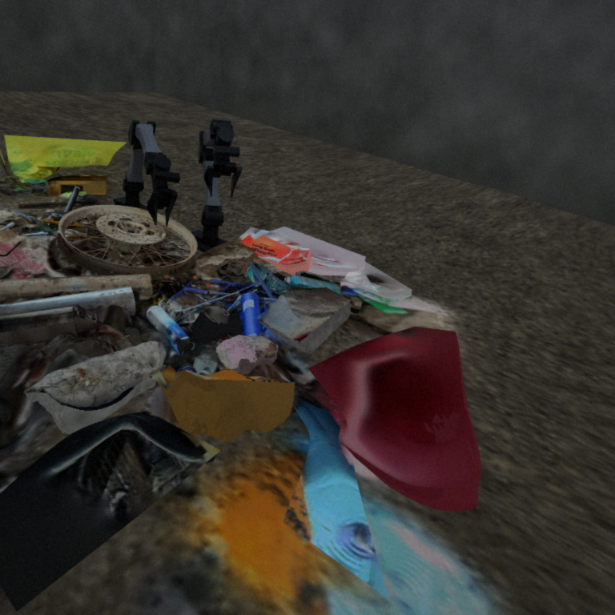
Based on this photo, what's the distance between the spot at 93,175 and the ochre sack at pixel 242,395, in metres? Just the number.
2.15
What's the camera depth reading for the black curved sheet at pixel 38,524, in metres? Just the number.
0.94
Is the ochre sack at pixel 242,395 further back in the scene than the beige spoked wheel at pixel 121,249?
No
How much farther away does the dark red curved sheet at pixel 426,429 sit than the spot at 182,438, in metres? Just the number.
0.20
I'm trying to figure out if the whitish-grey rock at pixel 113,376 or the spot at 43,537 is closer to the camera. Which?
spot at 43,537
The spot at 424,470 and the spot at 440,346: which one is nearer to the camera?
spot at 424,470
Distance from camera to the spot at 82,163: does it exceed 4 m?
No
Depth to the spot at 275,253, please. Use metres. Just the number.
2.07
